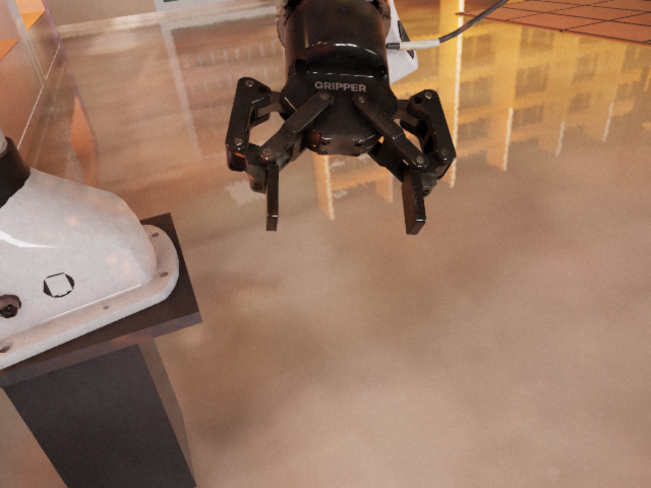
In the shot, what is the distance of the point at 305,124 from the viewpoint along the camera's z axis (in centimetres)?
31.6

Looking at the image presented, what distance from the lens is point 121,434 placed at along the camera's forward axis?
1.626 ft

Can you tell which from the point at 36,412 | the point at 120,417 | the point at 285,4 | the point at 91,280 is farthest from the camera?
the point at 120,417

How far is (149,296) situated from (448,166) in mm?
268

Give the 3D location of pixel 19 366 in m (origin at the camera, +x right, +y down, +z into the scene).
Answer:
(-0.233, 0.093, 0.375)

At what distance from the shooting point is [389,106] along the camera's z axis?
1.115 feet

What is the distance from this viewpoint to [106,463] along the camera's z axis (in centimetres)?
50.5

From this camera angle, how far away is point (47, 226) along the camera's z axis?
38.2 cm

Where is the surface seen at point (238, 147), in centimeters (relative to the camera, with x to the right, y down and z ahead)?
(-5.4, -6.0, 30.6)

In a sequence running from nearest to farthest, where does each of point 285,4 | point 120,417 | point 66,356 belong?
point 285,4 < point 66,356 < point 120,417

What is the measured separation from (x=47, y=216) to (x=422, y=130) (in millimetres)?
295

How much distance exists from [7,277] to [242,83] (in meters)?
0.23

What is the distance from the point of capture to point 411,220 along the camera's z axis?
1.033ft

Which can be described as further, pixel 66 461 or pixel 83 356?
pixel 66 461

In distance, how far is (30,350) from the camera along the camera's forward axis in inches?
15.02

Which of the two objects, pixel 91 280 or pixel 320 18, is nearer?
pixel 320 18

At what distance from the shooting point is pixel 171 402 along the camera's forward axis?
57.7cm

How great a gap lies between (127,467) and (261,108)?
41.1cm

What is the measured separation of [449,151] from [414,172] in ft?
0.10

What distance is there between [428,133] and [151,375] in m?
0.34

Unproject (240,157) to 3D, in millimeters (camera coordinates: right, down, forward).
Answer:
(-54, -55, 312)

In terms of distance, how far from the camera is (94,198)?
43.0cm

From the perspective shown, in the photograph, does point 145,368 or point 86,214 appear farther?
point 145,368
